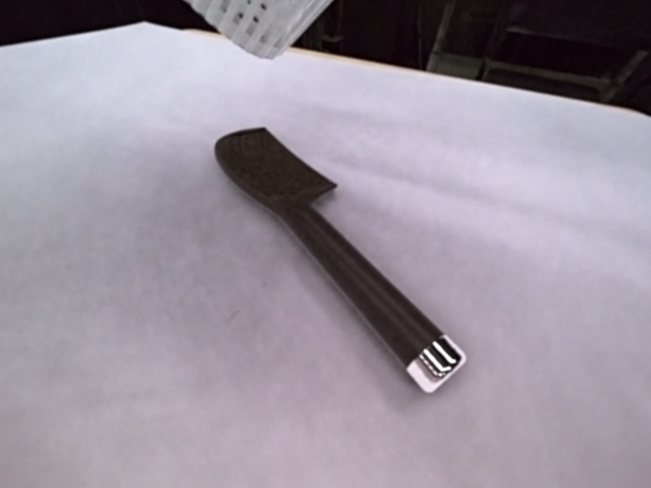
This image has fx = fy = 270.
What's the distance from my viewpoint to the dark comb at x=429, y=361, in cm? Return JSON.
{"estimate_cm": 8.6}
What's the distance from my viewpoint to the spot at x=619, y=449, in cm? Return JSON.
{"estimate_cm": 8.8}
What's the distance from my viewpoint to the spot at x=594, y=471, in cm? Return JSON.
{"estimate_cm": 8.4}
What's the distance from my viewpoint to the spot at x=167, y=366, in cm? Return JSON.
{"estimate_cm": 10.1}
